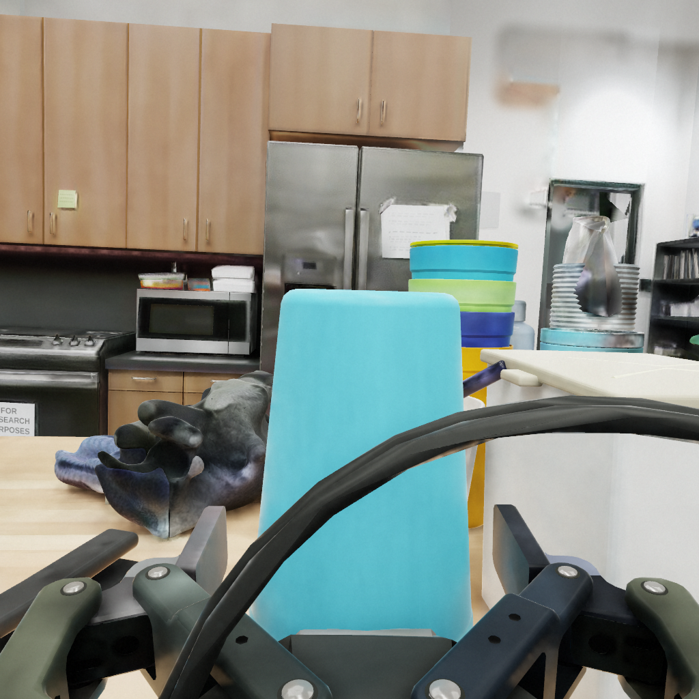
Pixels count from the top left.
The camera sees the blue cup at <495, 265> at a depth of 45.4 centimeters.
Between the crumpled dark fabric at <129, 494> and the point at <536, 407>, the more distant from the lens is the crumpled dark fabric at <129, 494>.
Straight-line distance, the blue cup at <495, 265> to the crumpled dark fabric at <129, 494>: 32.0 centimeters.
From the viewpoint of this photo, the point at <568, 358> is 32.6 centimeters away.
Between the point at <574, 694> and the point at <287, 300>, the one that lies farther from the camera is the point at <574, 694>.
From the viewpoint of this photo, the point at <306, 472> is 16.3 centimeters away.
